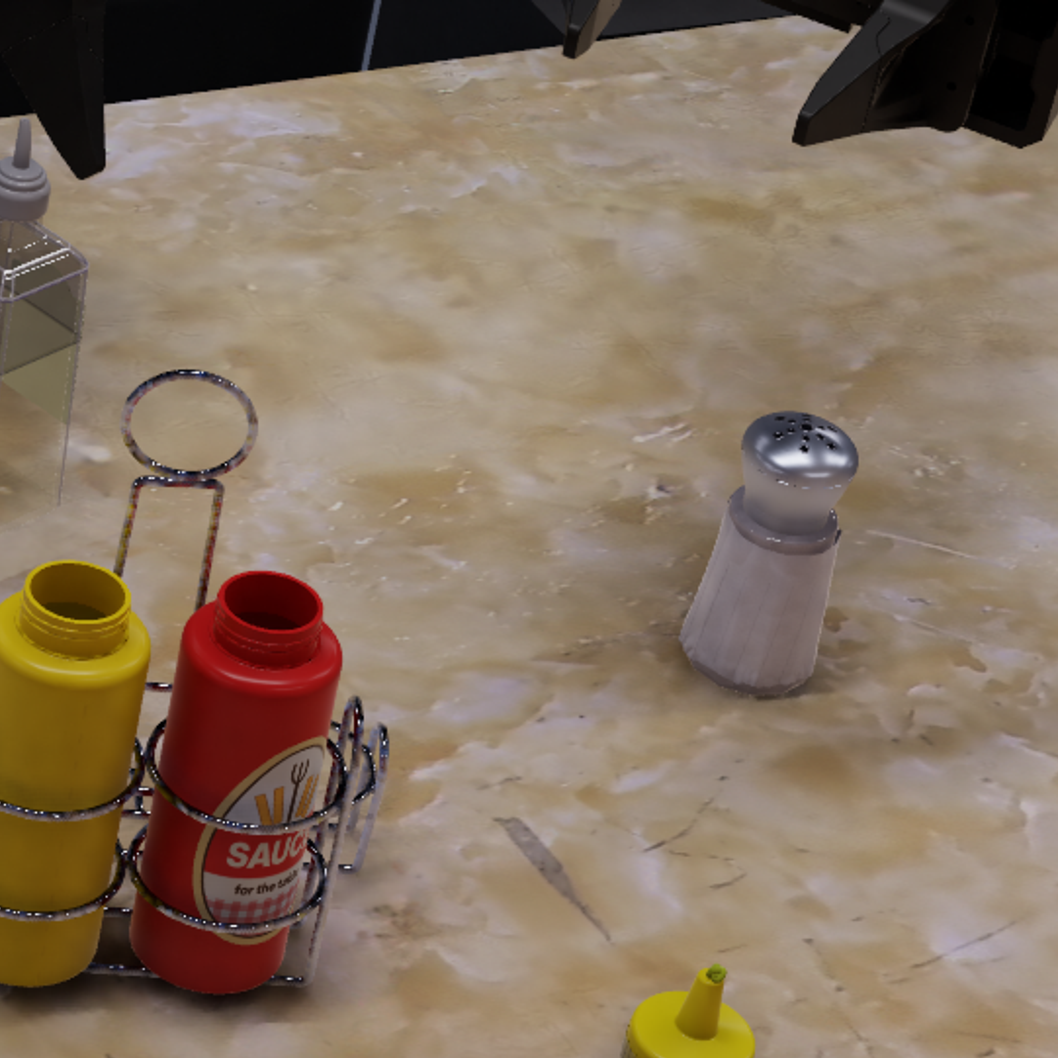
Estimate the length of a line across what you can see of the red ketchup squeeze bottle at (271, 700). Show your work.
Actual span ≈ 4.6 cm
Opposite edges: (174, 681), (332, 712)
Apparent span = √((332 - 174)² + (712 - 681)²) = 161 px
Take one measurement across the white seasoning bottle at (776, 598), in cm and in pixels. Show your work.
Actual span ≈ 4.2 cm
Opposite edges: (702, 578), (824, 611)
Apparent span = √((824 - 702)² + (611 - 578)²) = 126 px
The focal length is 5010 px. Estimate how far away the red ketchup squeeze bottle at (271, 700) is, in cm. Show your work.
Depth = focal length · actual span / apparent span = 5010 · 4.6 / 161 = 143.1 cm
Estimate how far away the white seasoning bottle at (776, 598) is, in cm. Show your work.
Depth = focal length · actual span / apparent span = 5010 · 4.2 / 126 = 167.0 cm
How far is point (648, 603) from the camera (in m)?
1.680
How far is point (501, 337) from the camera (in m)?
1.798
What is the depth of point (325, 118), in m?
1.902
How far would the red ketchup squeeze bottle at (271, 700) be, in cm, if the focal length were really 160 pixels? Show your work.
Depth = focal length · actual span / apparent span = 160 · 4.6 / 161 = 4.6 cm
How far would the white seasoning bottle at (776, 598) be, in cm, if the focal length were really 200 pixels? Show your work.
Depth = focal length · actual span / apparent span = 200 · 4.2 / 126 = 6.7 cm
